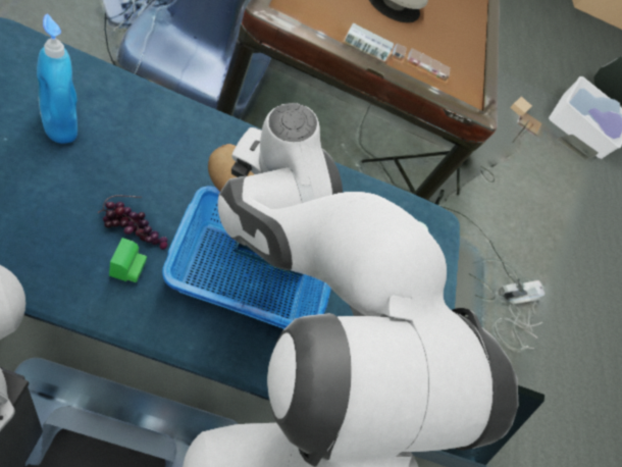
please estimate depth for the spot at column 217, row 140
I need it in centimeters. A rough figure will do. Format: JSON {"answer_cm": 140}
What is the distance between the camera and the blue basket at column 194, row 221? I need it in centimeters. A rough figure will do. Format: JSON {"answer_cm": 116}
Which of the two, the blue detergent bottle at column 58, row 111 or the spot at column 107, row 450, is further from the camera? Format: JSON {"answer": "spot at column 107, row 450"}
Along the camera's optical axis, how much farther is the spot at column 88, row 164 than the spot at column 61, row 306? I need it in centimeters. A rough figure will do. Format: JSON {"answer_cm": 19}
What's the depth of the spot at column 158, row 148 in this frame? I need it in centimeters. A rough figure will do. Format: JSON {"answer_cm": 132}
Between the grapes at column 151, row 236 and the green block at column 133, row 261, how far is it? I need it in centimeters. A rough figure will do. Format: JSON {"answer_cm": 8}
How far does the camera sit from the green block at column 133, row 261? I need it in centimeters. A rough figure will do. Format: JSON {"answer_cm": 110}
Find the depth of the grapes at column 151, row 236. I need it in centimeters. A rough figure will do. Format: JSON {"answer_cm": 117}
